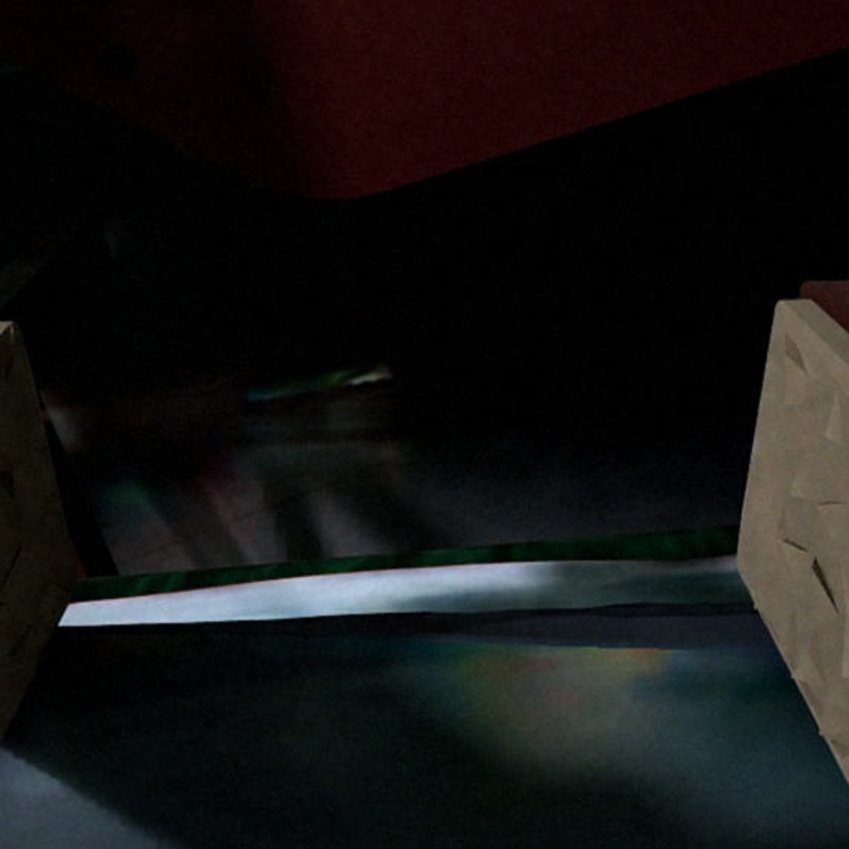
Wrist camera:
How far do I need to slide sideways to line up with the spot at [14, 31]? Compared with the fingertips, the spot at [14, 31] sits off to the side by 14.2 cm to the left.
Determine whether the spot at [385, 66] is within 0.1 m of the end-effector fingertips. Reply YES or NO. NO
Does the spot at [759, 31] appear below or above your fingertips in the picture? In the picture, the spot at [759, 31] is above the fingertips.
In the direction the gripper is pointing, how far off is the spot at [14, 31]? The axial distance from the jaws to the spot at [14, 31] is 31.8 cm.
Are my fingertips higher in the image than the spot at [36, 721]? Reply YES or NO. YES.
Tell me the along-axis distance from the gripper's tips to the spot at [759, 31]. Along the tool axis, the spot at [759, 31] sits beyond the tool tip by 31.6 cm.
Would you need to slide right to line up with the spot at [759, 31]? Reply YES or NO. YES
